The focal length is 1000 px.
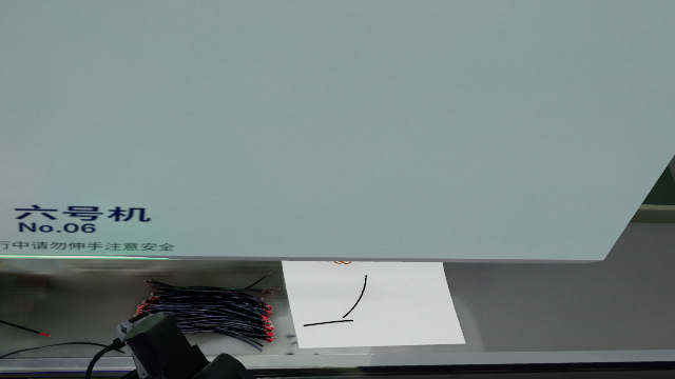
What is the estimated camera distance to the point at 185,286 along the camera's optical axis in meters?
1.685

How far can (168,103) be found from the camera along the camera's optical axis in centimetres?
109.0

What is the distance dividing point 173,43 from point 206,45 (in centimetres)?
3.3

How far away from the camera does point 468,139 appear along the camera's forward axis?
120.3 centimetres

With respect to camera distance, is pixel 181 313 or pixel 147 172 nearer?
pixel 147 172

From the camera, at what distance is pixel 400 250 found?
1362 millimetres

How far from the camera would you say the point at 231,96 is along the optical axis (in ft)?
3.589

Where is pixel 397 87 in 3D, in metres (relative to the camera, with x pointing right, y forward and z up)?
(0.067, 1.119, 0.114)

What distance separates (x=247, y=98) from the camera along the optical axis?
1.100 metres

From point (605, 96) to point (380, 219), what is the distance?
32.5 cm

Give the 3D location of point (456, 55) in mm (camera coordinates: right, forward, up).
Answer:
(129, 1092, 147)

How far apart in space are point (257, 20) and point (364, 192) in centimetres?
31.7

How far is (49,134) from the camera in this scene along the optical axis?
1101 millimetres

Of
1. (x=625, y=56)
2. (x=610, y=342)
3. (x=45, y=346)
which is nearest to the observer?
(x=625, y=56)

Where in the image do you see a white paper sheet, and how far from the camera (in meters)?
(404, 308), 1.763 meters

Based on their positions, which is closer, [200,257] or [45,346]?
[200,257]

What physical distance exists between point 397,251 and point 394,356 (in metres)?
0.397

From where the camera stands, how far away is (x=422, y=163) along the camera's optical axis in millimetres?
1227
